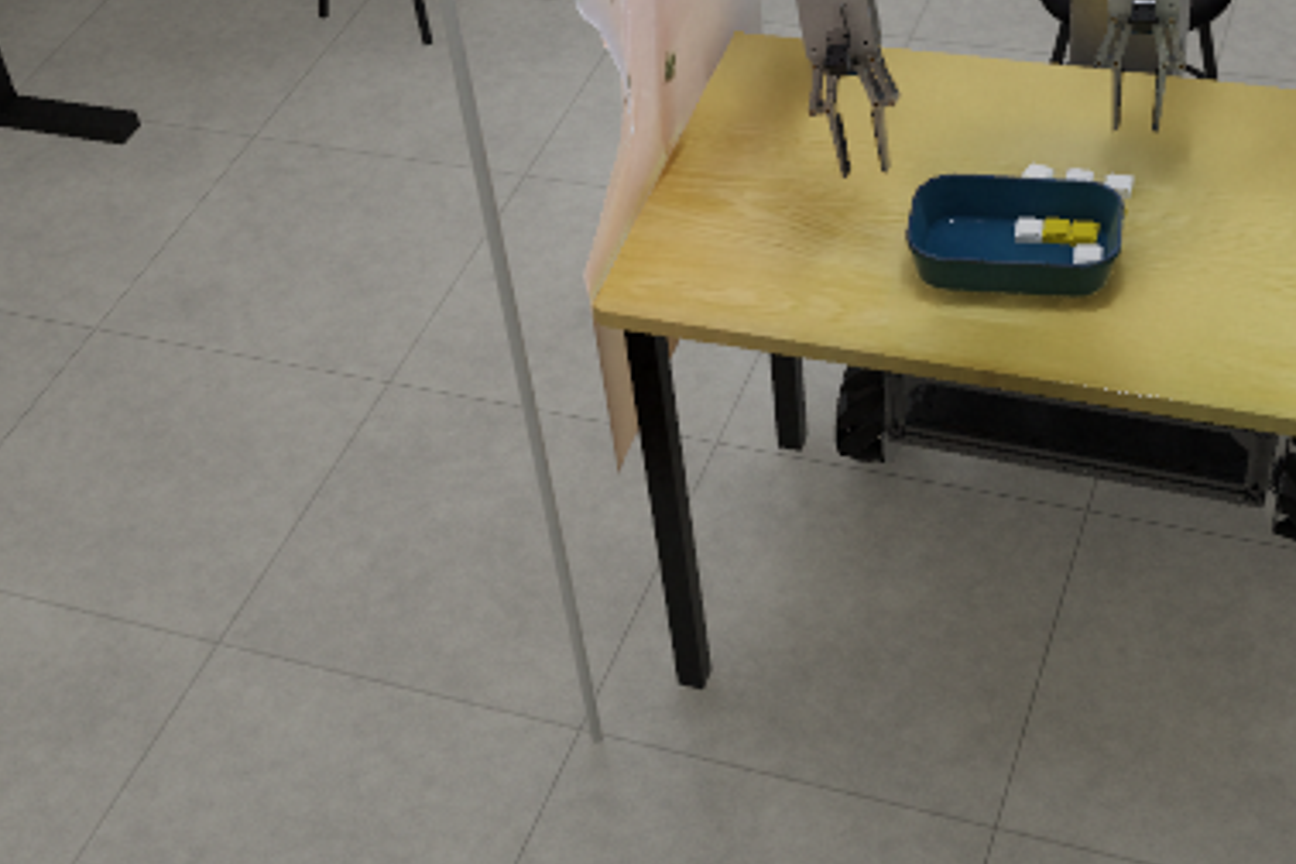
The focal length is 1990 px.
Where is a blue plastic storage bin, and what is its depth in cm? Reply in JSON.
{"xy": [958, 252], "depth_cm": 236.8}
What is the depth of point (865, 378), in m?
3.038
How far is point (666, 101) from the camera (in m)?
2.561
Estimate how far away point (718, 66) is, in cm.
270.9
